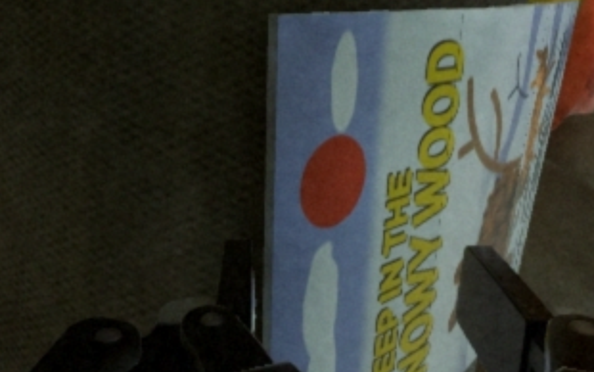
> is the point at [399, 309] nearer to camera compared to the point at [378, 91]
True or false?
false
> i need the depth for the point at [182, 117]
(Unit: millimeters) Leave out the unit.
186
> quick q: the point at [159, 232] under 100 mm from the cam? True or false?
false
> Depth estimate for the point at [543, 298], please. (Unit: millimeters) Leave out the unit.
495
